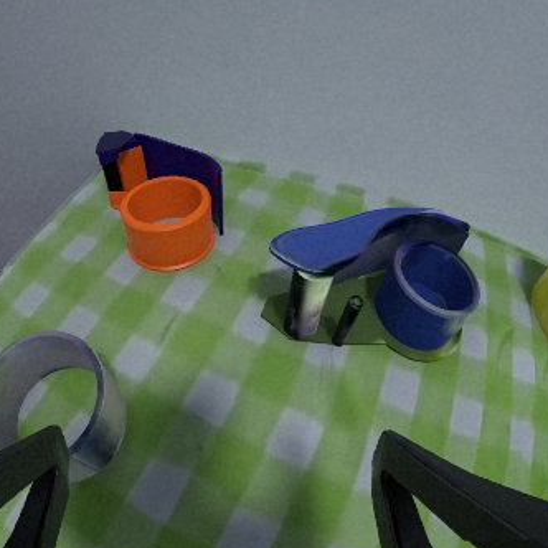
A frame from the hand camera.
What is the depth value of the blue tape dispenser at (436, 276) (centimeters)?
26.3cm
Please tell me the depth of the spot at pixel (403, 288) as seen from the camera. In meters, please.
0.216m
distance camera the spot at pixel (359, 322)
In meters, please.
0.247m
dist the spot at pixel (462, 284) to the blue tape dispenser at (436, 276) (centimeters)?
2.7cm
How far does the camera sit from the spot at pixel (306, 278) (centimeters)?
18.9cm
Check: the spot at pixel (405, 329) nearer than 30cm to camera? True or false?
true
